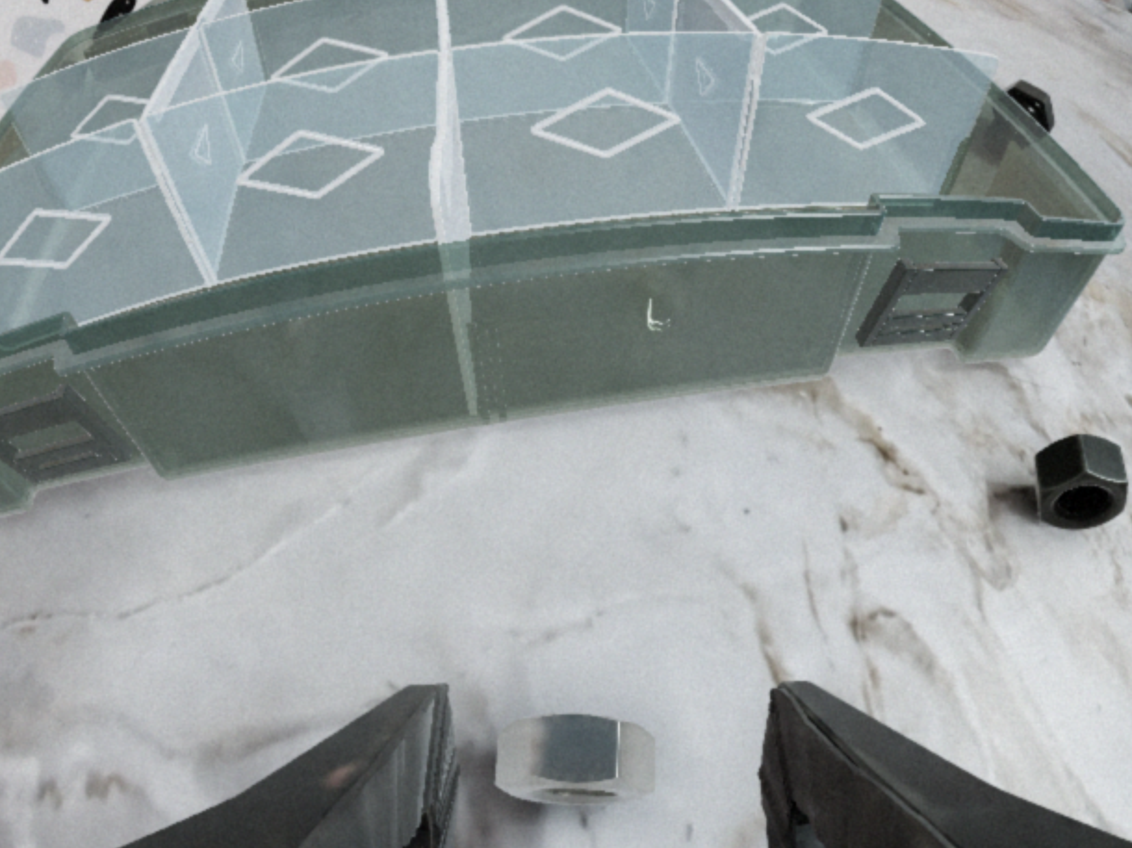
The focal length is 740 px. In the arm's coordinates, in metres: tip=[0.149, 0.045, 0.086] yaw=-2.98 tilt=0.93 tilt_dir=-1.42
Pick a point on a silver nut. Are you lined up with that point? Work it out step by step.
Silver nut: at (596, 763)
Where the gripper would land if lowered straight down: (606, 777)
Gap right in the image ≈ -0.002 m
Gap up in the image ≈ 0.002 m
Image right, in the arm's axes = (cos(yaw), sin(yaw)) = (cos(-2.98), sin(-2.98)) = (-0.987, -0.161)
Image up, in the arm's axes = (-sin(yaw), cos(yaw)) = (0.161, -0.987)
Move = gap right · image right + gap up · image up = -0.002 · (-0.987, -0.161) + 0.002 · (0.161, -0.987) = (0.002, -0.002) m
Target = tip + move = (0.149, 0.045) + (0.002, -0.002) = (0.151, 0.043) m
Distance to move = √(0.002² + (-0.002)²) = 0.003 m
Lined up (within 0.02 m)? 0.003 < 0.02, so yes
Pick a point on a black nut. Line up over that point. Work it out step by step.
Black nut: at (1095, 474)
Where the gripper would land if lowered straight down: (606, 777)
Gap right in the image ≈ 0.102 m
Gap up in the image ≈ 0.054 m
Image right, in the arm's axes = (cos(yaw), sin(yaw)) = (cos(-2.98), sin(-2.98)) = (-0.987, -0.161)
Image up, in the arm's axes = (-sin(yaw), cos(yaw)) = (0.161, -0.987)
Move = gap right · image right + gap up · image up = 0.102 · (-0.987, -0.161) + 0.054 · (0.161, -0.987) = (-0.092, -0.070) m
Target = tip + move = (0.149, 0.045) + (-0.092, -0.070) = (0.057, -0.025) m
Distance to move = √((-0.092)² + (-0.070)²) = 0.116 m
Lined up before the move (within 0.02 m)? 0.116 ≥ 0.02, so no
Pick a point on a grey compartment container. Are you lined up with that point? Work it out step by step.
Grey compartment container: at (221, 171)
Where the gripper would land if lowered straight down: (606, 777)
Gap right in the image ≈ -0.090 m
Gap up in the image ≈ 0.125 m
Image right, in the arm's axes = (cos(yaw), sin(yaw)) = (cos(-2.98), sin(-2.98)) = (-0.987, -0.161)
Image up, in the arm's axes = (-sin(yaw), cos(yaw)) = (0.161, -0.987)
Move = gap right · image right + gap up · image up = -0.090 · (-0.987, -0.161) + 0.125 · (0.161, -0.987) = (0.109, -0.109) m
Target = tip + move = (0.149, 0.045) + (0.109, -0.109) = (0.258, -0.064) m
Distance to move = √(0.109² + (-0.109)²) = 0.154 m
Lined up (within 0.02 m)? 0.154 ≥ 0.02, so no
